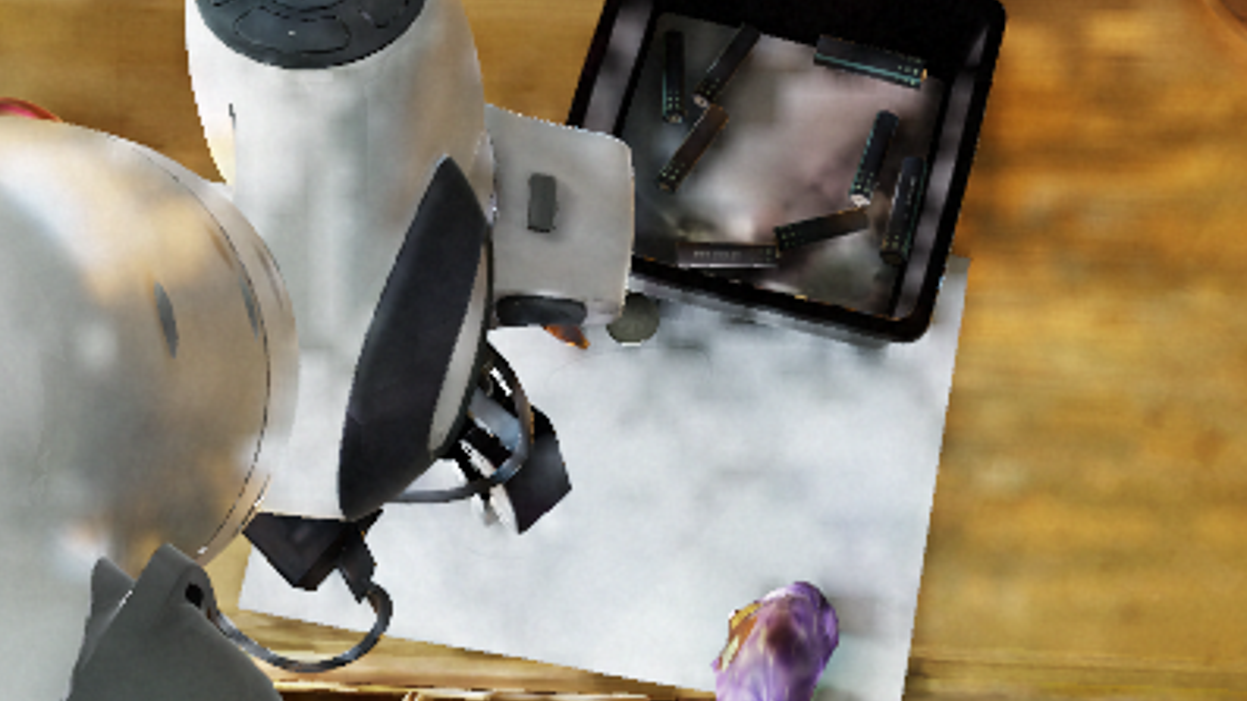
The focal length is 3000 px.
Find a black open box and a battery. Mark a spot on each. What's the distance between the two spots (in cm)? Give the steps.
Black open box: pixel (852, 293), depth ≈ 130.8 cm
Battery: pixel (903, 73), depth ≈ 133.9 cm
Offset in the image plane ≈ 10.2 cm
Depth offset = 133.9 - 130.8 = 3.1 cm
Total distance = √(offset in the image plane² + depth offset²) = √(10.2² + 3.1²) = 10.7 cm
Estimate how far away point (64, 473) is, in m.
0.546
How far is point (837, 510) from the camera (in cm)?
127.3
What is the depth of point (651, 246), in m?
1.316
